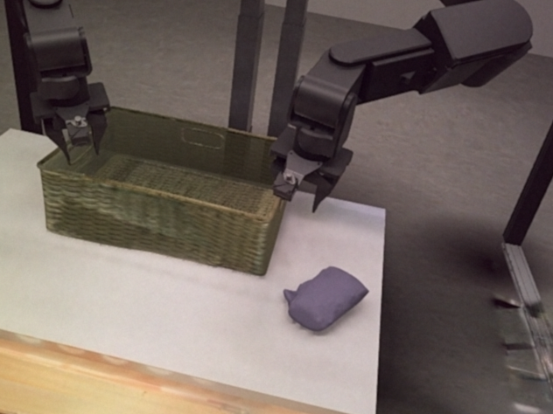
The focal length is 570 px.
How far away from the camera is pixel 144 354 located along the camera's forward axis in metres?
0.754

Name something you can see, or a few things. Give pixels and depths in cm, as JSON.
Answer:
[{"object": "purple folded cloth", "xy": [343, 291], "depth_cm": 82.6}]

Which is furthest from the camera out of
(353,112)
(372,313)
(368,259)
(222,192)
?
(222,192)

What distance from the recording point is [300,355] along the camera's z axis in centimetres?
78.7

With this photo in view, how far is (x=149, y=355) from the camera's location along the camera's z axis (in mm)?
754

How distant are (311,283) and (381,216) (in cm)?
32.2

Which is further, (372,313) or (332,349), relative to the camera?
(372,313)

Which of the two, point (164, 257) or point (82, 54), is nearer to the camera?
point (82, 54)

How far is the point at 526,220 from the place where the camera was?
6.762 feet

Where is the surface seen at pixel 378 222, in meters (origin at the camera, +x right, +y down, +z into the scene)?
(0.196, 0.029, 1.089)

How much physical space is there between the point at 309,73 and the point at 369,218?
18.01 inches

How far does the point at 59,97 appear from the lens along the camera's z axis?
2.495 ft

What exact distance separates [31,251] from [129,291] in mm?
180

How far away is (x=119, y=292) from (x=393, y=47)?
1.714 ft

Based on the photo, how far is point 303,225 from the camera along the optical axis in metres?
1.048

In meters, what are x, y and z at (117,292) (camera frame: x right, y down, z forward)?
(-0.236, 0.127, 0.843)

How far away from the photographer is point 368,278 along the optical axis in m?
0.946

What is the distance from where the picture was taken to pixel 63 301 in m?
0.813
